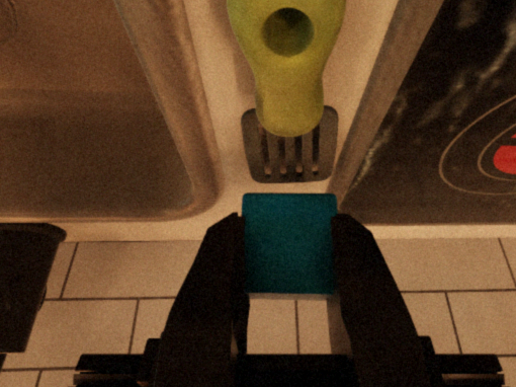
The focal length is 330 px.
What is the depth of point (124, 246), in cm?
22.3
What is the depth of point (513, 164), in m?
0.14
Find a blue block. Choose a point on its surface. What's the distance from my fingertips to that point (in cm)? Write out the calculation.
Where the fingertips would meet: pixel (288, 232), depth ≈ 10.9 cm
Blue block: pixel (304, 274), depth ≈ 9.1 cm
Ahead = object depth - fingertip depth = 9.1 - 10.9 = -1.8 cm
Right of the fingertips ≈ 0.4 cm
Down from the fingertips ≈ 0.8 cm
Total distance = sqrt(ahead^2 + right^2 + down^2) = sqrt((-1.8)^2 + 0.4^2 + 0.8^2) = 2.0 cm
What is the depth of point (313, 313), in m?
0.21
